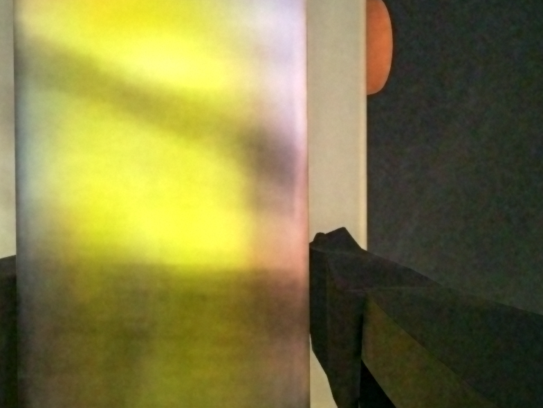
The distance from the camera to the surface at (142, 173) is 0.118 m.
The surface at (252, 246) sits 0.119 m from the camera.
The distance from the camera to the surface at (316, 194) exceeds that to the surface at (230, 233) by 0.063 m.
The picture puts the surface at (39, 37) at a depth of 0.116 m.
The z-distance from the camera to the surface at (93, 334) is 0.119 m.
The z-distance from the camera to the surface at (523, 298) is 0.300 m.
